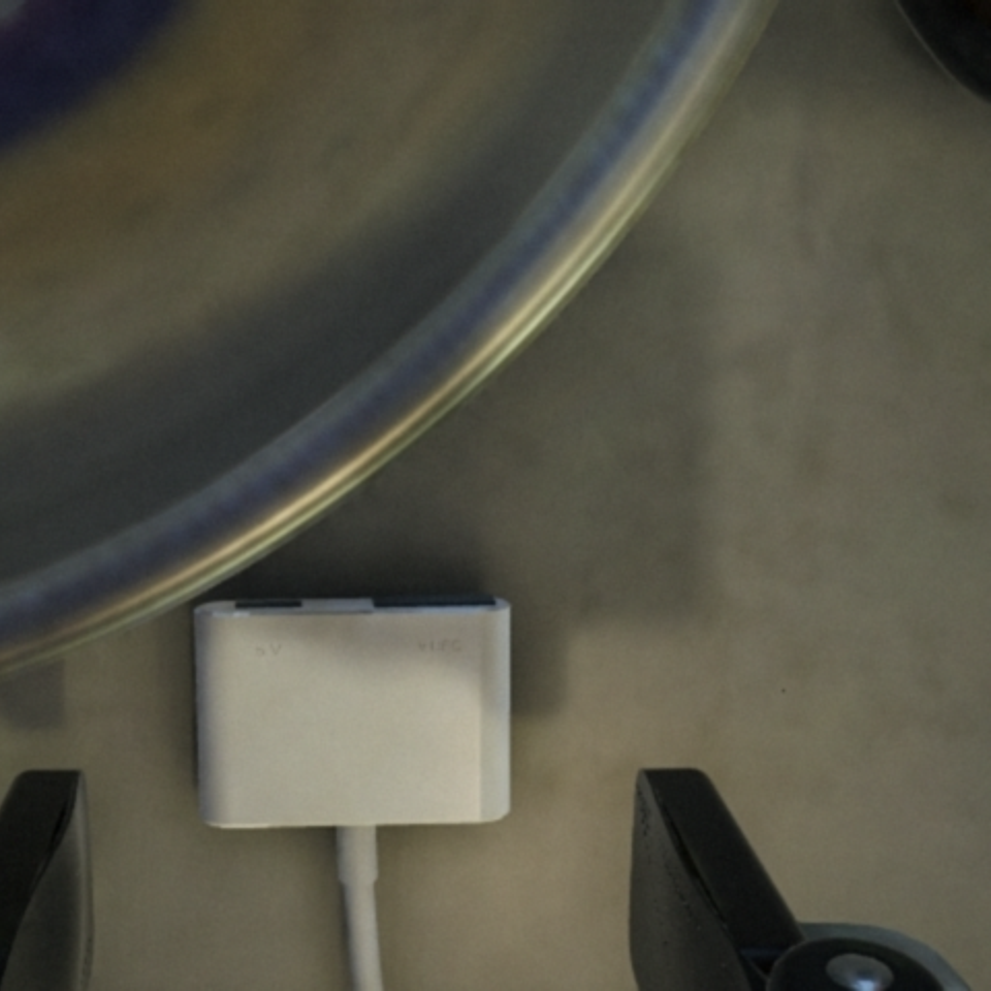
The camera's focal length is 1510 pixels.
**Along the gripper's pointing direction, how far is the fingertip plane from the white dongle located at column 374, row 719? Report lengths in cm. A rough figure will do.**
2

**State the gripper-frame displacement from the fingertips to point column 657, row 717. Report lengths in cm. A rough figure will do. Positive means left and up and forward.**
(-4, +0, +3)

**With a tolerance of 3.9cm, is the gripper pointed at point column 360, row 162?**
no

